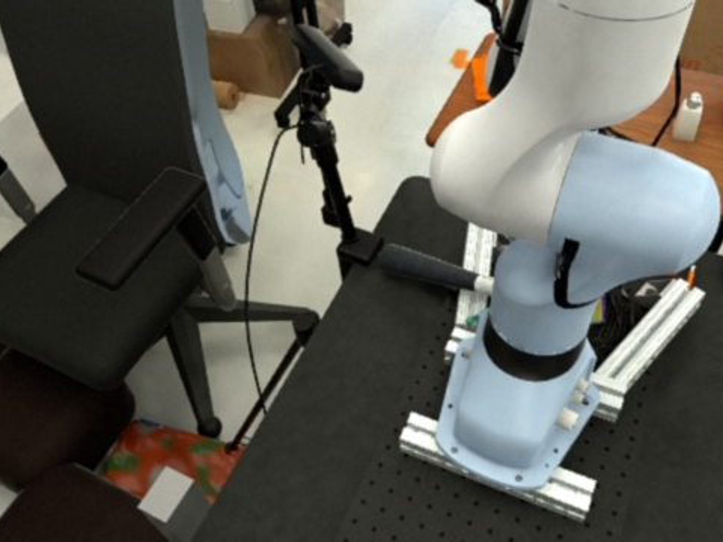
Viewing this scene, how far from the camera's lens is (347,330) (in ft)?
3.39

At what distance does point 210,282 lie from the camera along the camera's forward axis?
1.44 m

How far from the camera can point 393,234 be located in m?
1.14

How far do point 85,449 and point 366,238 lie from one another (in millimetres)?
906

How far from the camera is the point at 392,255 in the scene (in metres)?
1.05

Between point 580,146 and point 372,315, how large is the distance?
511 millimetres

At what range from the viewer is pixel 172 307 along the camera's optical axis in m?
1.47

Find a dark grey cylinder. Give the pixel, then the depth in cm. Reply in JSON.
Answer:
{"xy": [464, 279], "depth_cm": 96.8}

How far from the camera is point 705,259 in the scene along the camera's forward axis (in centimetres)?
105.7

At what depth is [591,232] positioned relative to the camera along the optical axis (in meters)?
0.59

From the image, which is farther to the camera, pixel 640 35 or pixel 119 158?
pixel 119 158

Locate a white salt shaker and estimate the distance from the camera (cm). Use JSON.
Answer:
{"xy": [689, 110], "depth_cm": 115.0}

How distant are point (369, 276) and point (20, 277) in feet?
2.78

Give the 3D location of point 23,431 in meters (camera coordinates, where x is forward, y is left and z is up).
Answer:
(1.538, 0.734, -0.348)

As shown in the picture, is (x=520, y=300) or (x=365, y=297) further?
(x=365, y=297)

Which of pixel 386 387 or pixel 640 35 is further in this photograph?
pixel 386 387

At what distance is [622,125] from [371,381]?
2.147 ft

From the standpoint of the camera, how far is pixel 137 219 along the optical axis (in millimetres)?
1185

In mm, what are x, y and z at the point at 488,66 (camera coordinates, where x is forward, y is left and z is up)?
(827, -150, 240)
